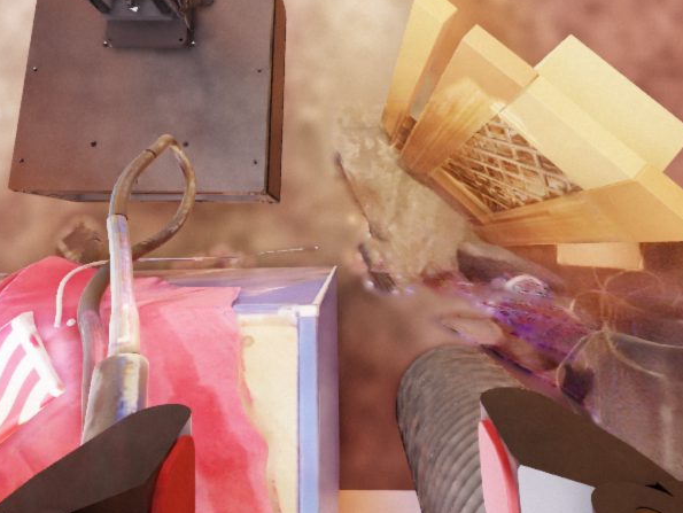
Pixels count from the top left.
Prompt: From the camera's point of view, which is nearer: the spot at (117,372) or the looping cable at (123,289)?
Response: the spot at (117,372)

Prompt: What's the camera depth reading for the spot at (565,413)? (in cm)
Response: 12.8cm

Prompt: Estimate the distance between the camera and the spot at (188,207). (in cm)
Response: 44.9cm

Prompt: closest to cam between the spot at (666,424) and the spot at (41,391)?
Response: the spot at (41,391)

